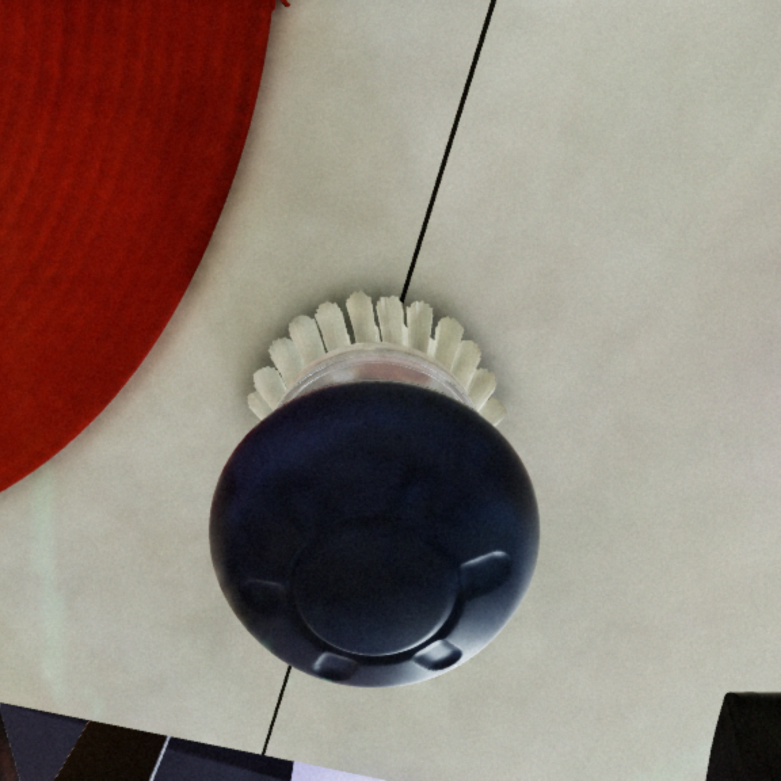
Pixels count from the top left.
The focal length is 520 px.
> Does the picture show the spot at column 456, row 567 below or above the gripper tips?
The spot at column 456, row 567 appears above the gripper tips in the picture.
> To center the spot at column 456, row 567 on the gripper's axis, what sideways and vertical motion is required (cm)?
The in-plane displacement from the gripper axis to the spot at column 456, row 567 amounts to 1.3 cm to the right and 1.1 cm up.
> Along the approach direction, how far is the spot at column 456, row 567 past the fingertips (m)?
Around 0.007 m forward.
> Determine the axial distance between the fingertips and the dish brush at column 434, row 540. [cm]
Still 0.7 cm.
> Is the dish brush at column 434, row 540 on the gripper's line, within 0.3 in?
no
